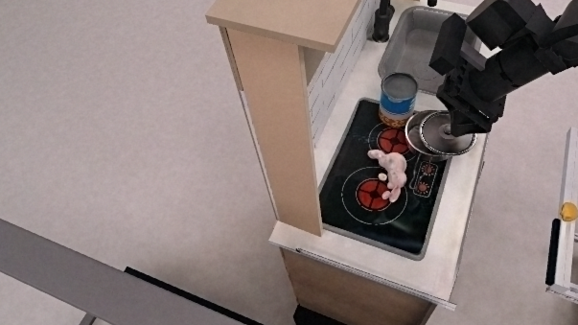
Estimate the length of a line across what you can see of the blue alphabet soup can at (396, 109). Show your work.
Actual size ≈ 5.8 cm
Edge pixels: (379, 107), (412, 111)
Size in pixels = √((412 - 379)² + (111 - 107)²) = 33 px
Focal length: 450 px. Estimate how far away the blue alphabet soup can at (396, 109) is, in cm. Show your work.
Depth = focal length · actual size / size in pixels = 450 · 5.8 / 33 = 79.1 cm
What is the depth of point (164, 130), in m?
1.707
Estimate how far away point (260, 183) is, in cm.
155.0
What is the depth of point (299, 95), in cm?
42.0
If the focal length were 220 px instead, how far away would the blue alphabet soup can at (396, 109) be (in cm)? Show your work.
Depth = focal length · actual size / size in pixels = 220 · 5.8 / 33 = 38.7 cm
